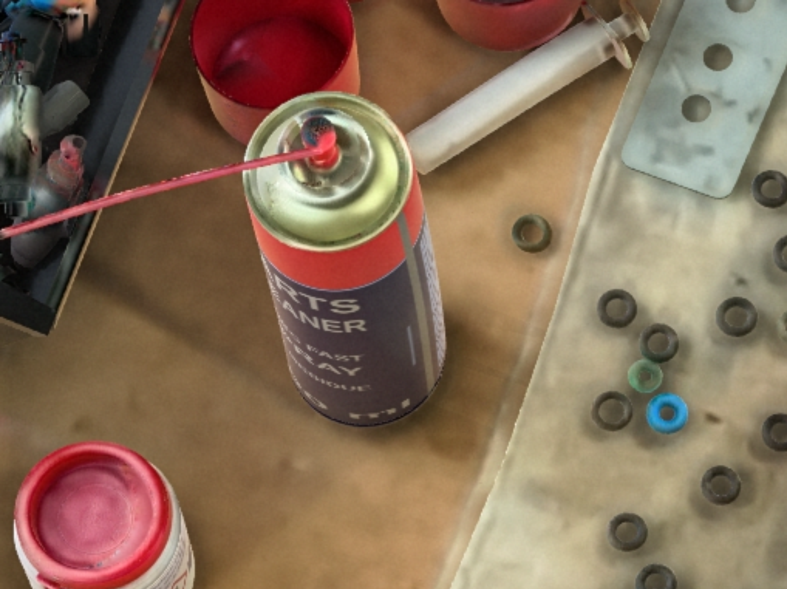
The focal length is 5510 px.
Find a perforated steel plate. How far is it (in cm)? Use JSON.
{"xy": [769, 27], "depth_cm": 189.4}
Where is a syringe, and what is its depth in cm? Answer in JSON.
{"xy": [537, 70], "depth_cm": 187.8}
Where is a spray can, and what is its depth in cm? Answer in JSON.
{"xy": [382, 337], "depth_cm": 177.6}
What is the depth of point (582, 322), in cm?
186.4
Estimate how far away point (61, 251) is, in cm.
182.8
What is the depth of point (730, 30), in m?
1.894
